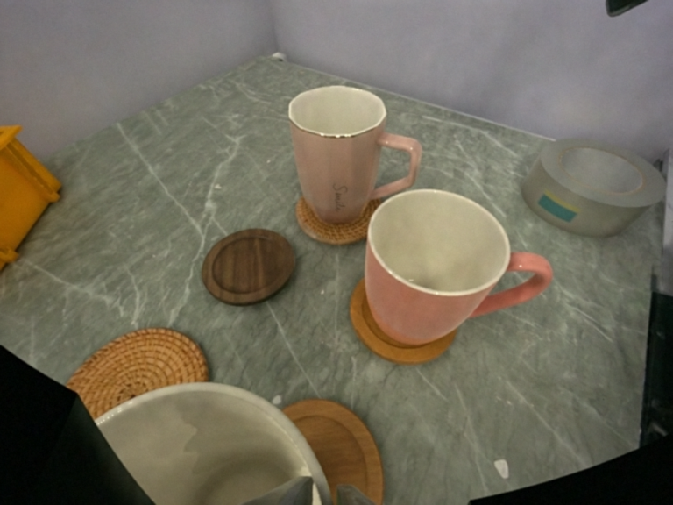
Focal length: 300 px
Question: Distance between the light pink cup at [342, 140] and the dark brown wooden coaster at [251, 274] please
Answer: roughly 0.149 m

Question: Distance between the spot at pixel [191, 334] and the spot at pixel [131, 179] please
Answer: roughly 0.254 m

Question: Distance between the spot at pixel [416, 361] and the spot at pixel [478, 8] please
Answer: roughly 0.502 m

